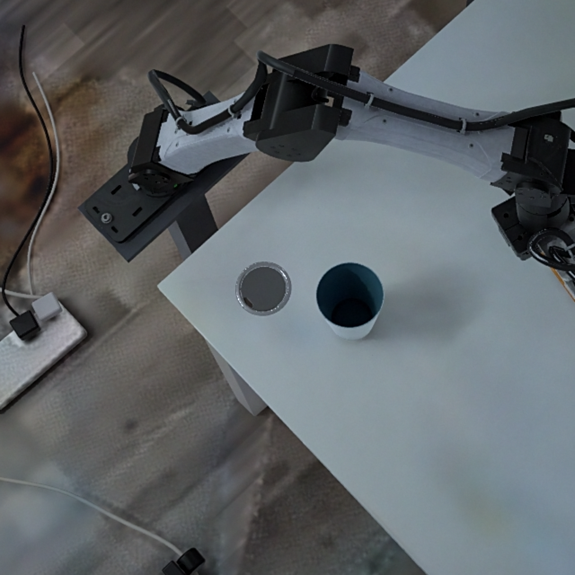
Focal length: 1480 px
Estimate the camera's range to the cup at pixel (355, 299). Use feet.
It's roughly 5.9 feet from the lens.
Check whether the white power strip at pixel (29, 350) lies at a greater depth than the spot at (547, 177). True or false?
True
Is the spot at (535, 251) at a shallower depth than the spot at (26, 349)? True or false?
True
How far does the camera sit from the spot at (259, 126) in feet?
It's 4.9 feet away.
